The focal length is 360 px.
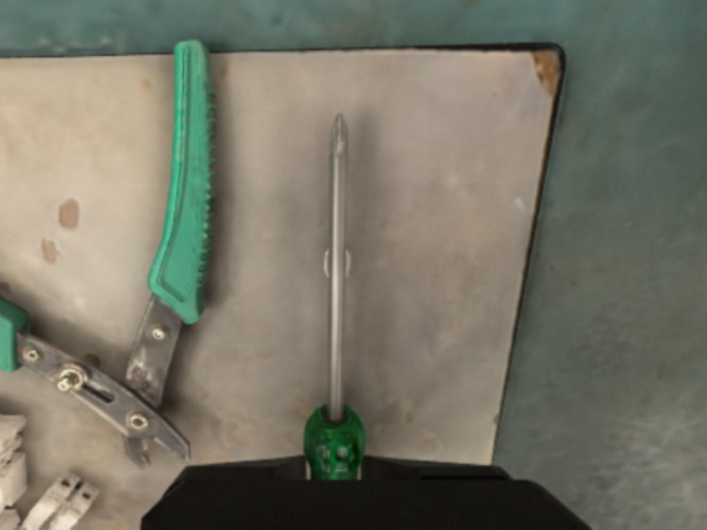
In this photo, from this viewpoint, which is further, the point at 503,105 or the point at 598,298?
the point at 598,298

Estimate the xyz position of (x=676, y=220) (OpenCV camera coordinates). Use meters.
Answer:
(0.108, -0.015, 0.131)

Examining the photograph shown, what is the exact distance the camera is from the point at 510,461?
0.514 ft

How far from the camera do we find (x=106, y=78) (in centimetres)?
10.1

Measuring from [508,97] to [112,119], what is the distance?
0.401 ft

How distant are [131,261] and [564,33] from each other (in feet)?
0.507

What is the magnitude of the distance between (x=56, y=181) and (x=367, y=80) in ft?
0.343

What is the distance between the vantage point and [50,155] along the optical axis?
0.346 ft

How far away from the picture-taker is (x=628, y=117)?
4.73 inches

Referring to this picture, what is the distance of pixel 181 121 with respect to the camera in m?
0.098

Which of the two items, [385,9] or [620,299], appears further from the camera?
[620,299]

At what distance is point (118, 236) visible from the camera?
0.115 meters

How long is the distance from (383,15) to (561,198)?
3.20 inches

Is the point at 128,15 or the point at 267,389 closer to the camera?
the point at 128,15

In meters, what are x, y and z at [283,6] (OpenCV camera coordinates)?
(-0.021, -0.075, 0.102)

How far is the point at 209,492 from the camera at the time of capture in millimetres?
60

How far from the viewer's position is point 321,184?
116 mm

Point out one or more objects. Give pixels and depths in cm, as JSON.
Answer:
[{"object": "green handled screwdriver", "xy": [338, 445], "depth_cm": 11.7}]
